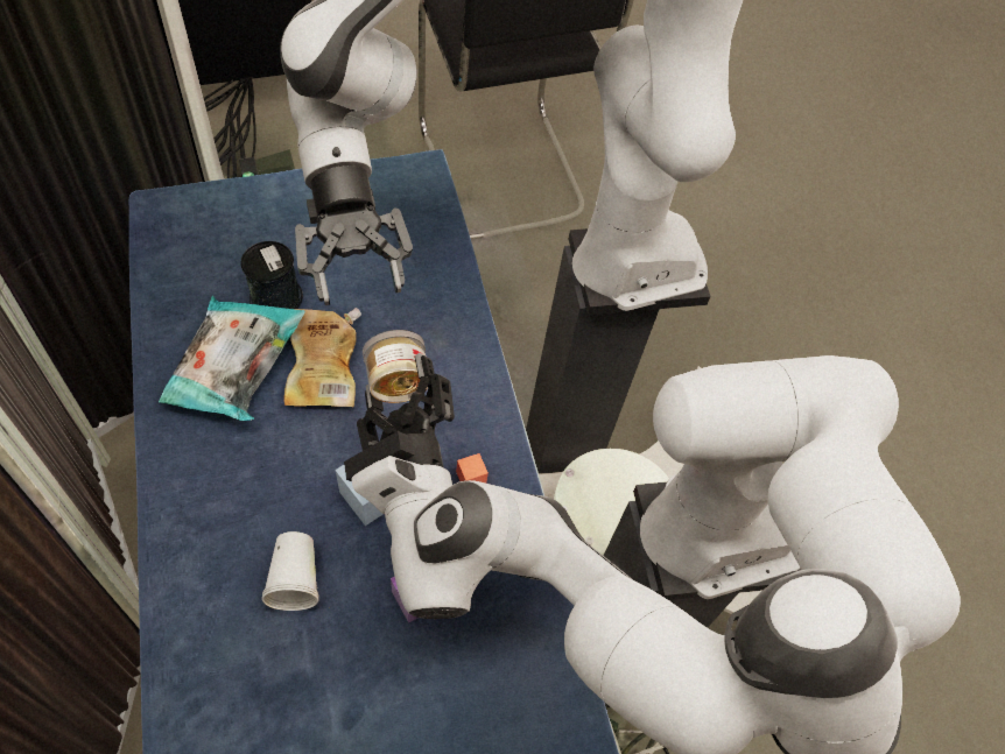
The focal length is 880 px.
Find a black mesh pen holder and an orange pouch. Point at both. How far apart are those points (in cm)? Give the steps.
Black mesh pen holder: pixel (255, 266), depth ≈ 139.0 cm
Orange pouch: pixel (325, 342), depth ≈ 140.7 cm
Offset in the image plane ≈ 16.1 cm
Depth offset = 140.7 − 139.0 = 1.7 cm
Distance = √(offset in the image plane² + depth offset²) = √(16.1² + 1.7²) = 16.2 cm
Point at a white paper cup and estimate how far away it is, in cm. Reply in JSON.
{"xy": [289, 550], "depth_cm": 118.5}
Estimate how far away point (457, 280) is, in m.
1.491
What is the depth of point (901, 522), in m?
0.748
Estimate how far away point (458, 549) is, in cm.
94.9
